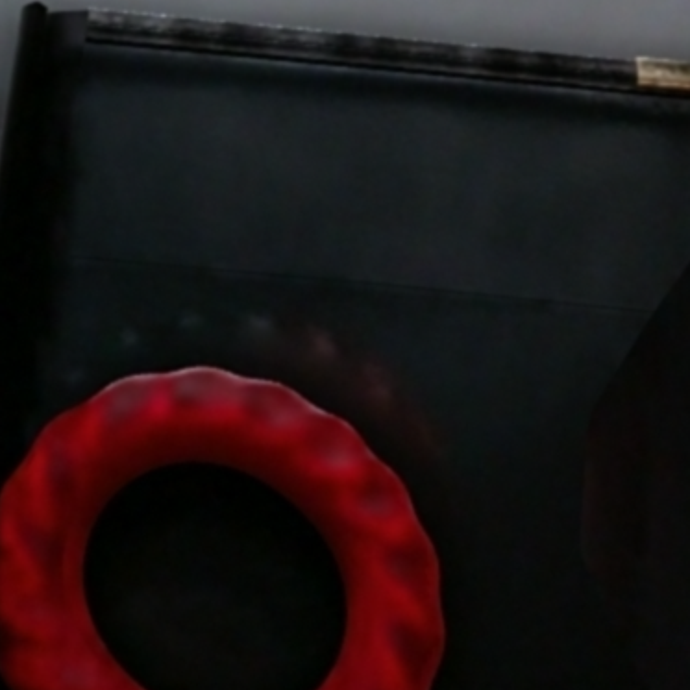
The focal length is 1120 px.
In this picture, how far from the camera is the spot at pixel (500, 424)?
21.6 cm
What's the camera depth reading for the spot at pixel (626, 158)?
23.2 cm
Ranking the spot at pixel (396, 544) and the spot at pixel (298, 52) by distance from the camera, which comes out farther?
the spot at pixel (298, 52)
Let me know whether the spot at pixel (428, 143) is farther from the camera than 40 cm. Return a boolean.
false
